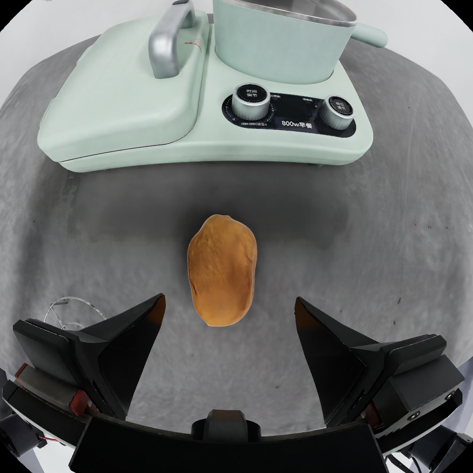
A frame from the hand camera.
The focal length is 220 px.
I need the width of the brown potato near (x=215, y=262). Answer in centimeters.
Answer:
About 5.1 centimeters across.
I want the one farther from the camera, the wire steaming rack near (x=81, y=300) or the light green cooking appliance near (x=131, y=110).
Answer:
The wire steaming rack, I'd say.
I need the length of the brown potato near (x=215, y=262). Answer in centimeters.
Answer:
8.6 centimeters or so.
